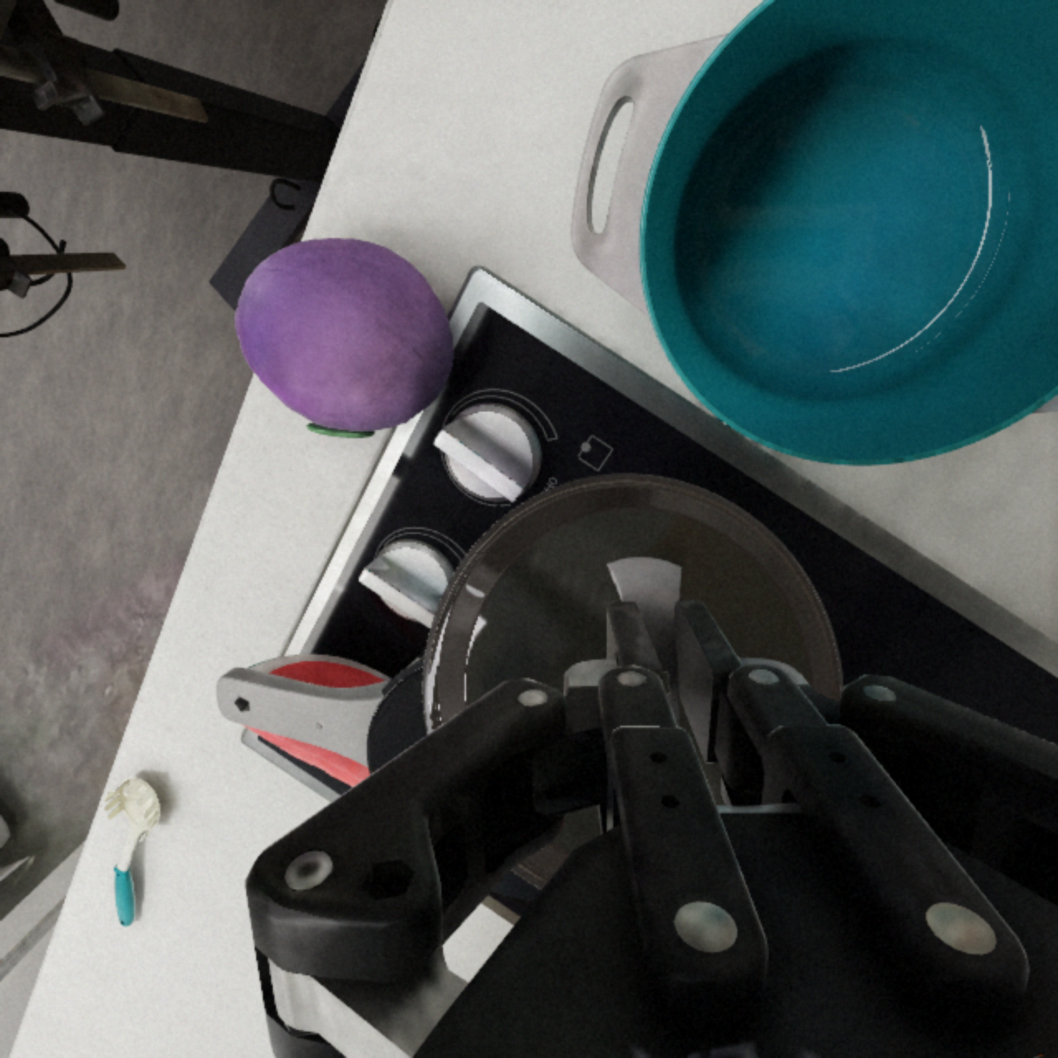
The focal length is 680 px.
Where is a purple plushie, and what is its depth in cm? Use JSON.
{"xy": [309, 318], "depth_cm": 22.6}
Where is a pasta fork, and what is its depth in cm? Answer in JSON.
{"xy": [136, 810], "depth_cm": 45.1}
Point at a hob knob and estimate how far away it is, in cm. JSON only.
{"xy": [471, 442], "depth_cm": 27.1}
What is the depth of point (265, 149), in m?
0.886
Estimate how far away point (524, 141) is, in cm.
24.5
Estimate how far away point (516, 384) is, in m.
0.274
